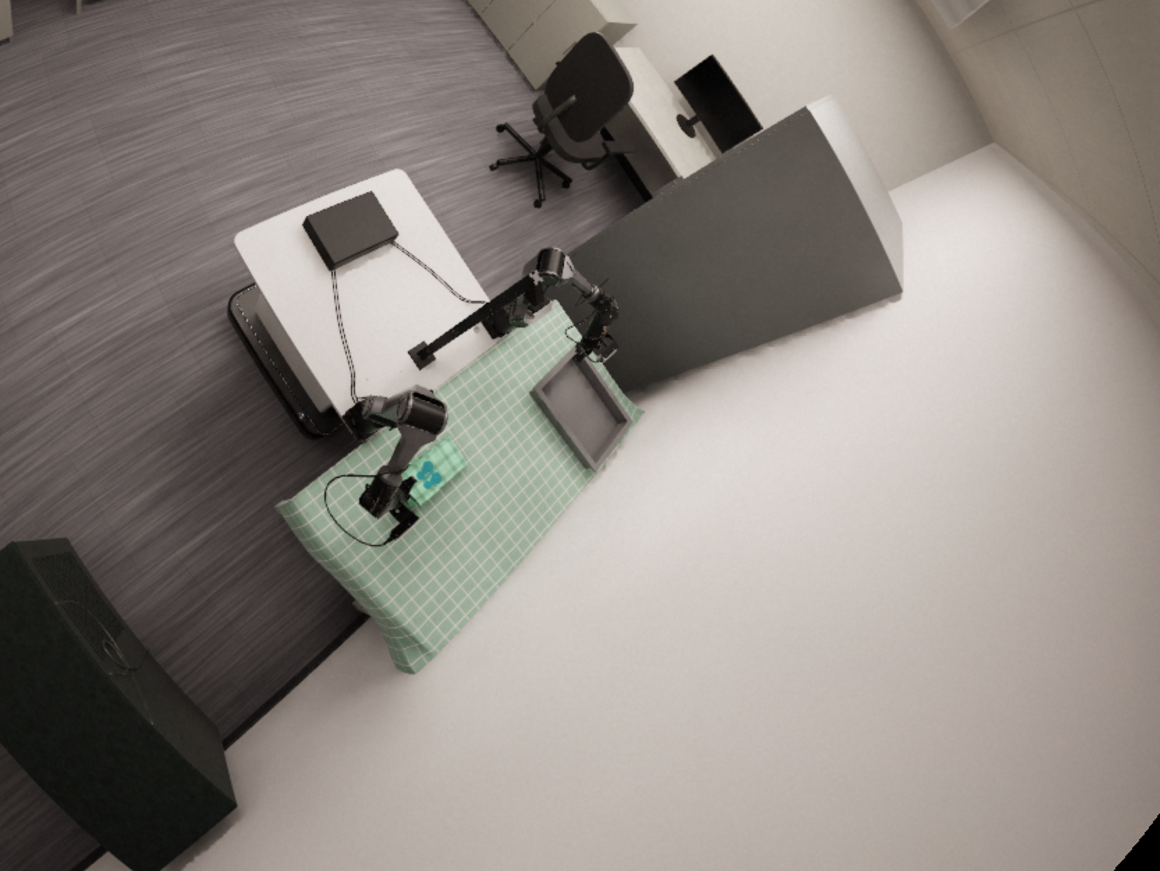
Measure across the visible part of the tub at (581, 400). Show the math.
Actual size ≈ 37.5 cm
Opposite edges: (552, 367), (612, 448)
Size in pixels = √((612 - 552)² + (448 - 367)²) = 101 px
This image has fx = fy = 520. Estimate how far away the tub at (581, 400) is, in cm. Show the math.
Depth = focal length · actual size / size in pixels = 520 · 37.5 / 101 = 193.1 cm
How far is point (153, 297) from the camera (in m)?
1.695
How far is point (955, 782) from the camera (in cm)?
33.2
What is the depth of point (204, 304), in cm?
183.2
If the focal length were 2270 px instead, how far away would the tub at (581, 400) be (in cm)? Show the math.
Depth = focal length · actual size / size in pixels = 2270 · 37.5 / 101 = 842.8 cm
